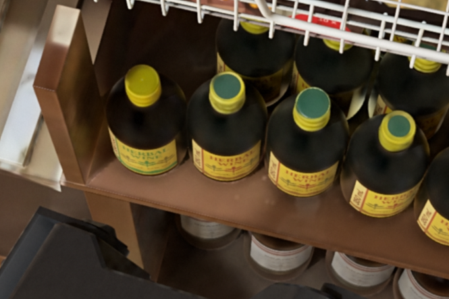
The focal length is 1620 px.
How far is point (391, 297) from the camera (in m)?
1.900
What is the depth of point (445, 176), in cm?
129.2
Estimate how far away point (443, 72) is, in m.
1.314
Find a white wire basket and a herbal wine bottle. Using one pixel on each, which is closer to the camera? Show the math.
White wire basket: at (347, 35), depth ≈ 92.9 cm
Herbal wine bottle: at (217, 106), depth ≈ 127.3 cm
Compare the depths: 92.9 < 127.3
Closer: white wire basket
